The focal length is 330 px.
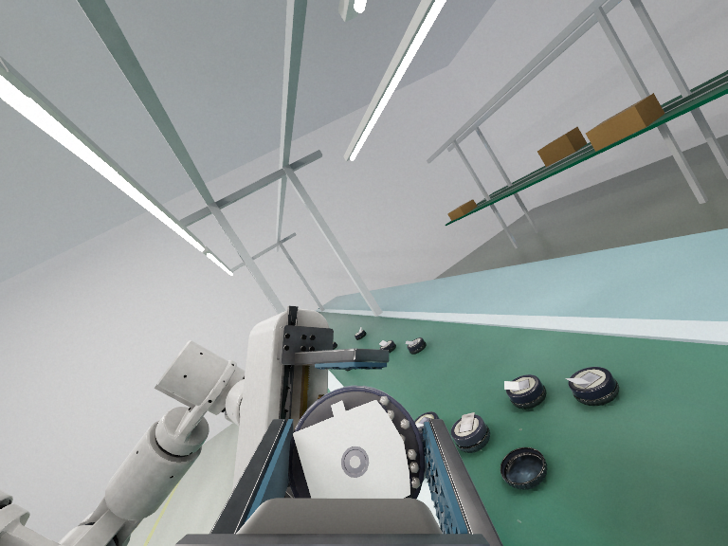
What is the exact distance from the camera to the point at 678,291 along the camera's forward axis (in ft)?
1.778

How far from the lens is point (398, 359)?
1.001m

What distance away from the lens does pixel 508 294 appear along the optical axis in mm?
958

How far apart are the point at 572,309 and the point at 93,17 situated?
40.15 inches

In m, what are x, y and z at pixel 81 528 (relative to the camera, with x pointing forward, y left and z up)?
(0.411, 0.349, -0.316)

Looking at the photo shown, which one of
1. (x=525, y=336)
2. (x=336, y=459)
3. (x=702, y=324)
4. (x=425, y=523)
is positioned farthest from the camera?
(x=525, y=336)

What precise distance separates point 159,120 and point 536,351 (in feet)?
3.430

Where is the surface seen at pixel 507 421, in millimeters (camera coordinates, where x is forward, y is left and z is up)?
(503, -217, -224)

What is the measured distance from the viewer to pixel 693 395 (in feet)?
1.222

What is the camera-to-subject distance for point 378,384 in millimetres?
917

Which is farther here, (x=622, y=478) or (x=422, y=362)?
(x=422, y=362)

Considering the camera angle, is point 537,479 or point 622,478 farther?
point 537,479

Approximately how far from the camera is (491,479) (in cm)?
42.6

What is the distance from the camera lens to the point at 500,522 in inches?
14.45

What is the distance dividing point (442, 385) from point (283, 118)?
3.599 ft

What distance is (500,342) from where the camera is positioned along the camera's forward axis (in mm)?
735

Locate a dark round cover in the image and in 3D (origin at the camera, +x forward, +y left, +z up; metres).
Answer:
[528,469], at (0.405, -0.200, -0.240)

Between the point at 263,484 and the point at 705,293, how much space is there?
67.8 cm
